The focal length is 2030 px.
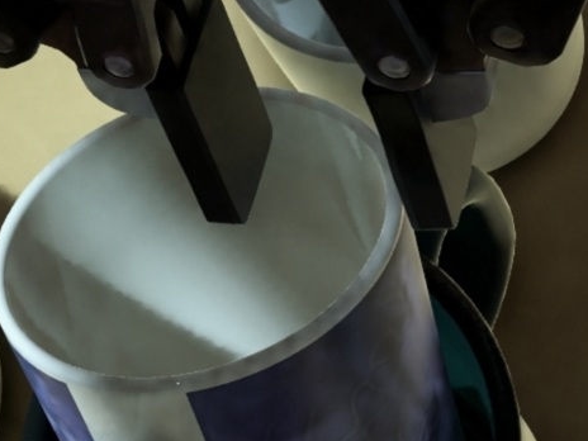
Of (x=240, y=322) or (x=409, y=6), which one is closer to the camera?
(x=409, y=6)

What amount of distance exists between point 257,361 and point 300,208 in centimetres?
7.4

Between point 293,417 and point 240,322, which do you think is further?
point 240,322

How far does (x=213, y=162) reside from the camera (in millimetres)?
328

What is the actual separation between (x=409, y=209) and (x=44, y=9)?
66 millimetres

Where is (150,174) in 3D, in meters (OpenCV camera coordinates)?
(-0.029, -0.009, 0.403)

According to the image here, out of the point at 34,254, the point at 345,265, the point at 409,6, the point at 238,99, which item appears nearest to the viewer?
the point at 409,6

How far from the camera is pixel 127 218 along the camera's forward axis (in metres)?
0.406

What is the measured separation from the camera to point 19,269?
381 millimetres

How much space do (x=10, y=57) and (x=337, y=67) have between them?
140mm

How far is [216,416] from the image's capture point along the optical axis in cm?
34.6

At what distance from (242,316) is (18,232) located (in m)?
0.069

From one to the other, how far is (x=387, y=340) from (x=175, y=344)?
83 mm

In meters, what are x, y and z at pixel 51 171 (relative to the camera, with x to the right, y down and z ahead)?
(-0.047, -0.009, 0.389)

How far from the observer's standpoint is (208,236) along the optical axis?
0.417 metres

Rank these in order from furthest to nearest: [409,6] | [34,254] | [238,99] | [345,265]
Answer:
[345,265] → [34,254] → [238,99] → [409,6]

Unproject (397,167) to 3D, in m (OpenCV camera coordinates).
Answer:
(0.016, -0.008, 0.317)

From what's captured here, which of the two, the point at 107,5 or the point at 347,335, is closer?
the point at 107,5

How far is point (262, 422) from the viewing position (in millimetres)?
350

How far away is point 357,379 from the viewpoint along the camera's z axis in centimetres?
35.6

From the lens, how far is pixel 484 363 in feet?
1.309

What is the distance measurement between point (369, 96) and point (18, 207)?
0.103 m

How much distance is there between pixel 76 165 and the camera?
393 mm
